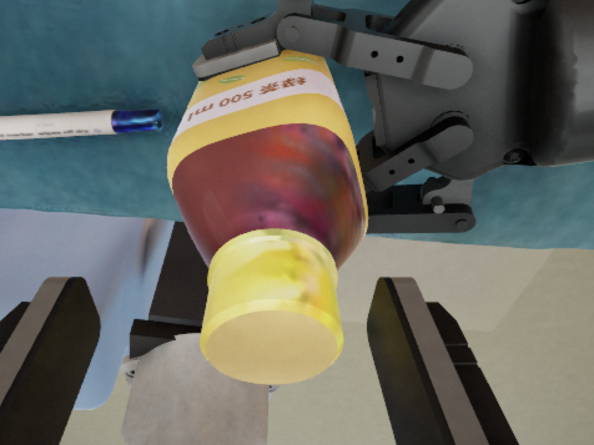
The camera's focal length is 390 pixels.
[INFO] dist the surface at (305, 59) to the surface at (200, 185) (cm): 6.7
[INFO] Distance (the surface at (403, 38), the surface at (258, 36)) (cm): 5.3
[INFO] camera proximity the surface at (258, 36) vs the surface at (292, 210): surface at (292, 210)
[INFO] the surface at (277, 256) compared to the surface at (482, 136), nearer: surface at (277, 256)
